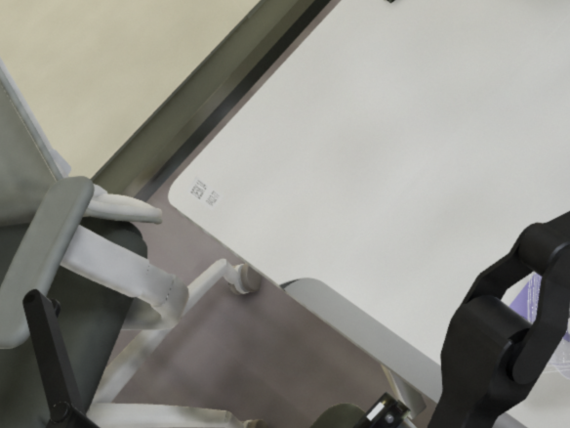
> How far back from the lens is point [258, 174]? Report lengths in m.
2.04
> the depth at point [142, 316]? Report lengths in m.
2.59
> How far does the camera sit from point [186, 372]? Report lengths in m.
2.95
